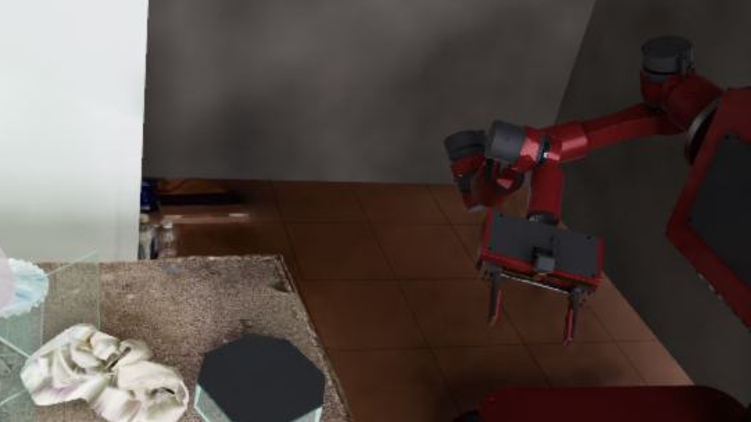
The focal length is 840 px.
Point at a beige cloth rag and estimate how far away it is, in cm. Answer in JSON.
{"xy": [143, 401], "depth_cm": 94.8}
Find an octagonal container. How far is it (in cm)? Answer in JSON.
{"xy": [242, 369], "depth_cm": 100.0}
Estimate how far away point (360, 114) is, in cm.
284.8
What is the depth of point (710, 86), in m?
1.428
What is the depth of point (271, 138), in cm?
281.7
